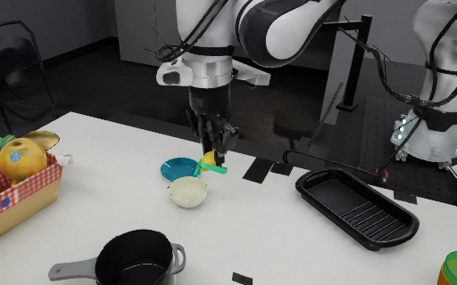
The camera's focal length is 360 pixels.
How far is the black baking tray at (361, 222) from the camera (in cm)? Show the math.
True size: about 25.0 cm
Edge pixels: (304, 174), (406, 242)
Size in the image = sqrt((406 - 304)^2 + (242 - 174)^2) = 123 px
Distance from the camera = focal length * true size / size in the image = 360 * 25.0 / 123 = 73.2 cm
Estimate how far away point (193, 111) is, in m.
0.726
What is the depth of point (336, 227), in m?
0.740
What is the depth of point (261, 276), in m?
0.627
